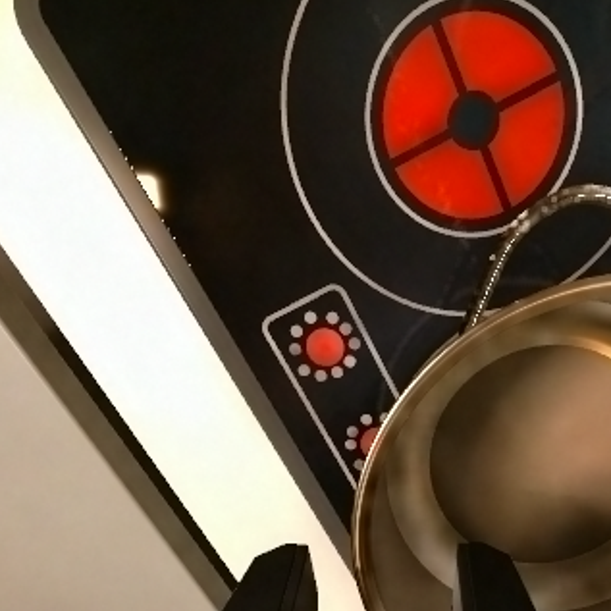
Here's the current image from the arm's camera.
Input: Which one is closer to the lens, the spot at pixel x=197, y=2 or the spot at pixel x=143, y=571, in this image? Reply in plain English.
Output: It's the spot at pixel x=197, y=2.
Input: Could you estimate how far the spot at pixel x=128, y=64 is from the camera (centimetres)? Reply in plain English.
Output: Depth: 15.7 centimeters.
Input: Any idea how far the spot at pixel x=230, y=430 is from the spot at pixel x=608, y=426 (centimetres)? Reply in plain English.
Output: About 12.9 centimeters, straight-line.
Input: What's the depth of the spot at pixel x=122, y=536 in this frame (centimetres)? Reply in plain English.
Output: Maybe 30.5 centimeters.
Input: Depth estimate for the spot at pixel x=230, y=430, please. I need it in centimetres. Reply in plain English.
Output: Roughly 16.0 centimeters.
Input: how far is it the spot at pixel x=490, y=218 to the spot at pixel x=197, y=2
I need it in centimetres. Reply in plain English.
Output: About 9.5 centimeters apart.
Input: Does the spot at pixel x=490, y=218 fall at a range of less than 7.1 centimeters from the camera? (yes/no)
Output: no
Input: Does the spot at pixel x=608, y=426 sit beyond the 7 centimeters mark from the camera? (yes/no)
Output: yes
